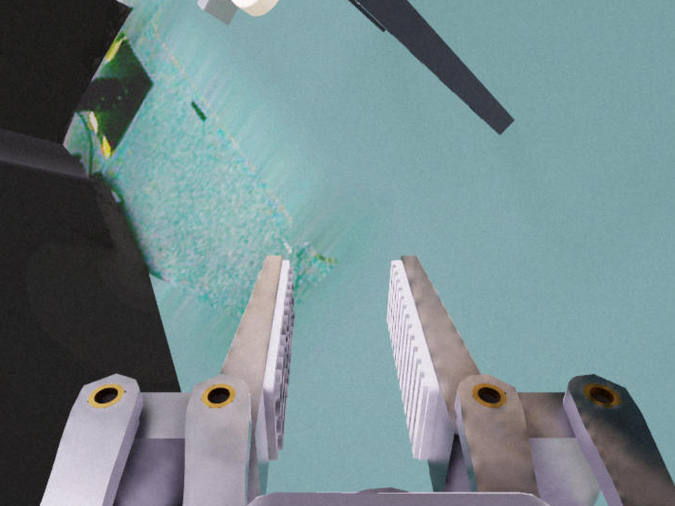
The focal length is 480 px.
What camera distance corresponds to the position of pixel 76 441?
0.247 ft

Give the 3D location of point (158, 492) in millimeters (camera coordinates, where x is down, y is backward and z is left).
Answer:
(45, -89, 34)

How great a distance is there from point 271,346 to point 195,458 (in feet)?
0.116

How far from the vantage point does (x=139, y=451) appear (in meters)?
0.083

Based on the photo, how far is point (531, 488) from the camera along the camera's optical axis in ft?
0.230

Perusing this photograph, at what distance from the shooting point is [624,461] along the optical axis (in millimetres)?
75

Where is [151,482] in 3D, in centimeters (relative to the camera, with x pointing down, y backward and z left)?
(4.3, -8.7, 3.5)

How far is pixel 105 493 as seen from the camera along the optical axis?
6.8 cm

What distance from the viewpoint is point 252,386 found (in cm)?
9.4

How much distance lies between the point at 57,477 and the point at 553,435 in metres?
0.081

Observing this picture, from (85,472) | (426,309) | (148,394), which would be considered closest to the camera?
(85,472)

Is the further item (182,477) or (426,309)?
(426,309)

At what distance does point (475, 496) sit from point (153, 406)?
0.231ft

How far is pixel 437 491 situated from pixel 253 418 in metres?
0.041

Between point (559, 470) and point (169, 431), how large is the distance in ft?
0.233

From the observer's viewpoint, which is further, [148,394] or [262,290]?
[262,290]

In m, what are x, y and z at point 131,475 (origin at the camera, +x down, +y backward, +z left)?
(0.041, -0.086, 0.038)

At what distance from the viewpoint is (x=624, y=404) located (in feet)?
0.279

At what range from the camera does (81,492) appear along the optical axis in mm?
68

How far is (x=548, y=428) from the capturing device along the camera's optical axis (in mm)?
86

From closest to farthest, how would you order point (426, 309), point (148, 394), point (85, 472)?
1. point (85, 472)
2. point (148, 394)
3. point (426, 309)

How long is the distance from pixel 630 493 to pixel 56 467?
85mm
